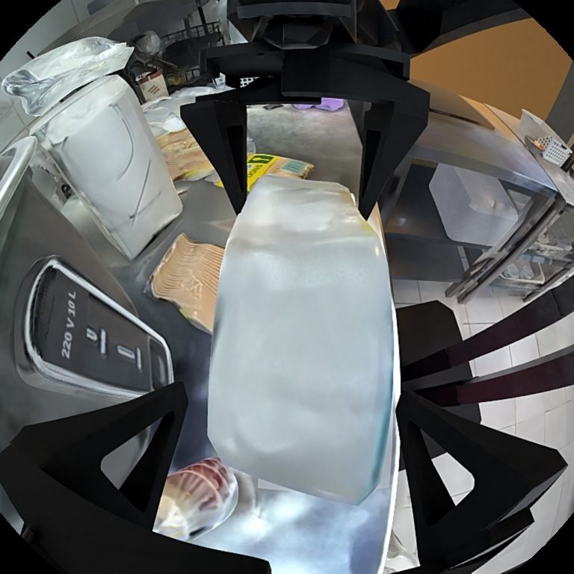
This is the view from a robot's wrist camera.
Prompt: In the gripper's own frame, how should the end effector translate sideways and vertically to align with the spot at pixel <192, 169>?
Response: 19.4 cm left; 16.2 cm up

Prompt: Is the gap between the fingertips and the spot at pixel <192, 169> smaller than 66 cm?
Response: yep

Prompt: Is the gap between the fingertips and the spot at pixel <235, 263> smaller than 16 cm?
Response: yep

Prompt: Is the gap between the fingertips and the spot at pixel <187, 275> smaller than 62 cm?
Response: yep

